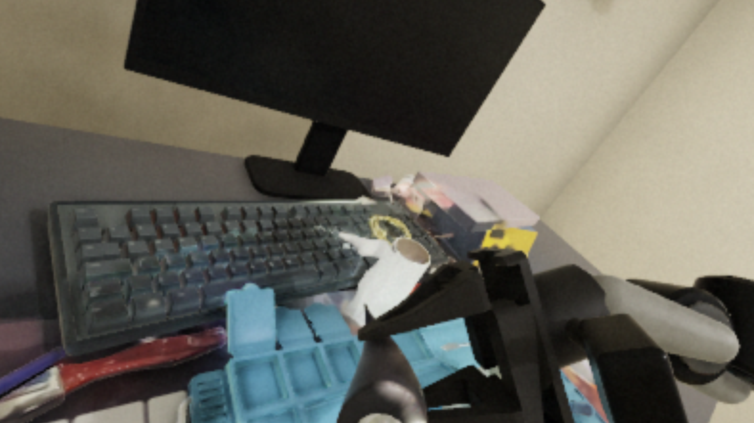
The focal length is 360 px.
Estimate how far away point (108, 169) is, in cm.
40.8
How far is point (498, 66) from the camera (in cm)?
65.7
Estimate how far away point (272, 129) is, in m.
0.898
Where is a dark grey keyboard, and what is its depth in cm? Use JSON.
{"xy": [100, 286], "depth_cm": 25.7}
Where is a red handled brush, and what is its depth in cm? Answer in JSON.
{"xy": [163, 355], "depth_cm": 26.4}
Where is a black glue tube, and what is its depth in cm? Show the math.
Pixel: (368, 397)
Endpoints: (346, 391), (426, 419)
Size in the image = sqrt((426 - 346)^2 + (419 - 391)^2) = 85 px
Physical size ≈ 3.6 cm
Depth = focal length * physical size / size in the image = 360 * 3.6 / 85 = 15.2 cm
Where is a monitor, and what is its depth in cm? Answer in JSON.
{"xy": [316, 12], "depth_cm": 44.0}
